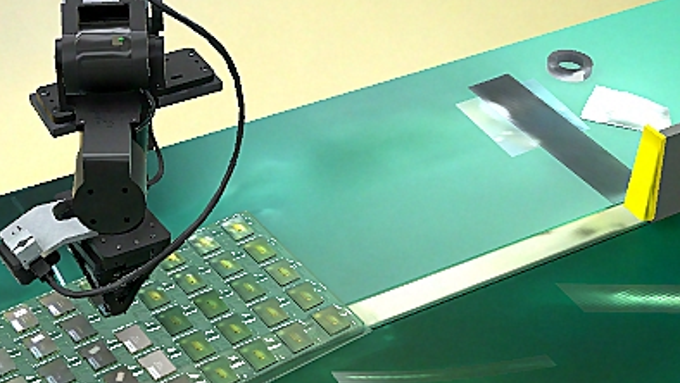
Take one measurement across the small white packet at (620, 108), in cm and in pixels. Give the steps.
Physical size: about 9.3 cm
Endpoints: (587, 102), (669, 118)
Size in the image = sqrt((669 - 587)^2 + (118 - 102)^2) = 84 px
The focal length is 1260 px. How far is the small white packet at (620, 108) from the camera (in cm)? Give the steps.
Depth = focal length * physical size / size in the image = 1260 * 9.3 / 84 = 139.5 cm
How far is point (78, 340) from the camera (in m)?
1.134
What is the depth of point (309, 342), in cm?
113.4
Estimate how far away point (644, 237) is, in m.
1.276
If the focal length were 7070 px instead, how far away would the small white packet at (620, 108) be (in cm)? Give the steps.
Depth = focal length * physical size / size in the image = 7070 * 9.3 / 84 = 782.8 cm
